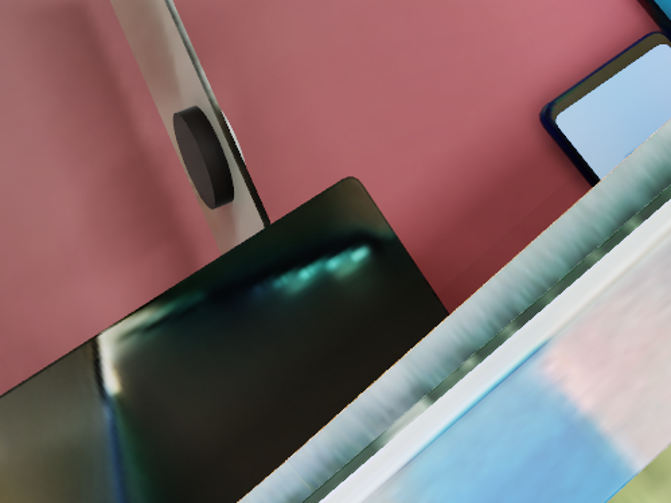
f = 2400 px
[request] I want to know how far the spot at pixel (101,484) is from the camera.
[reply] About 35.3 inches from the camera.
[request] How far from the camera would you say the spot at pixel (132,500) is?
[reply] About 35.3 inches.
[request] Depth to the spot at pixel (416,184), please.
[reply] Approximately 43.5 inches.
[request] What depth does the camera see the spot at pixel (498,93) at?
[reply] I'd say 44.1 inches.
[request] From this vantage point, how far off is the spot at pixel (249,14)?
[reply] Approximately 43.6 inches.
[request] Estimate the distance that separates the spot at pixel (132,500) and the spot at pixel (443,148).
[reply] Estimated: 11.2 inches.
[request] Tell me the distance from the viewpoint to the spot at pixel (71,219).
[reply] About 42.3 inches from the camera.
